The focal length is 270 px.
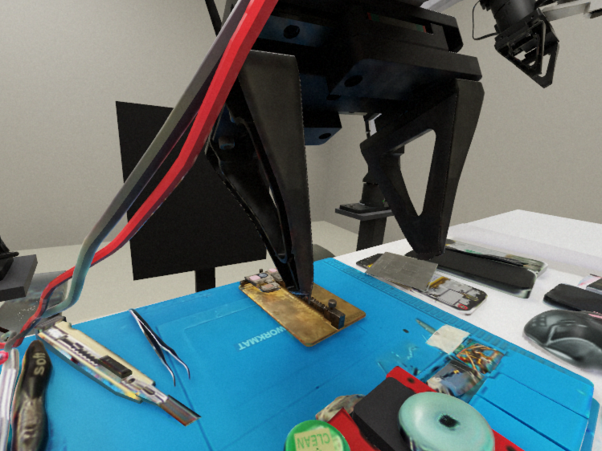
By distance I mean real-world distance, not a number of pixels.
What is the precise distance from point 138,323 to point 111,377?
5.7cm

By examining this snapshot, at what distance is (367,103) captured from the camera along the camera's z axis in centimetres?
13.7

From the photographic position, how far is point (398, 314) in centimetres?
29.6

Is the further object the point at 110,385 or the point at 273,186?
the point at 110,385

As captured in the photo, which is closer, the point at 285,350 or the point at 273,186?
the point at 273,186

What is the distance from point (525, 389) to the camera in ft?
0.670

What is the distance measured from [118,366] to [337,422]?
0.495ft

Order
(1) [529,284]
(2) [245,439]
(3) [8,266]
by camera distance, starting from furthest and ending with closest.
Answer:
(1) [529,284], (3) [8,266], (2) [245,439]

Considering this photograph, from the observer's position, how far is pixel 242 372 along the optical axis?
19.9 centimetres

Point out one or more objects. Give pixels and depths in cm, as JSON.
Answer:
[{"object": "mint green round disc", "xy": [462, 450], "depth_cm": 12.9}, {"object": "red cable", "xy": [237, 50], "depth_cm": 3.3}, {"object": "gray metal stencil", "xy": [406, 272], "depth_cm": 38.9}, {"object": "black mouse", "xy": [579, 336], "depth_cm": 24.8}]

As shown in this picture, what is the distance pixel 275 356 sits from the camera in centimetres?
21.8

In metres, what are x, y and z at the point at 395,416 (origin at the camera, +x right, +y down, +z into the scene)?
(0.052, 0.108, 0.157)

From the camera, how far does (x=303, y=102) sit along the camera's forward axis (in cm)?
12.3

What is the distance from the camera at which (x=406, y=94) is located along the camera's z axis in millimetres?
121

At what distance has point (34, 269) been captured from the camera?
0.297 meters

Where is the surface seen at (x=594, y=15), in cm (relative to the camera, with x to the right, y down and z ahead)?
(47.9, -34.7, 47.5)

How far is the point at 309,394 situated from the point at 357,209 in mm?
558

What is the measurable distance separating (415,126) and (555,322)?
25.9 centimetres
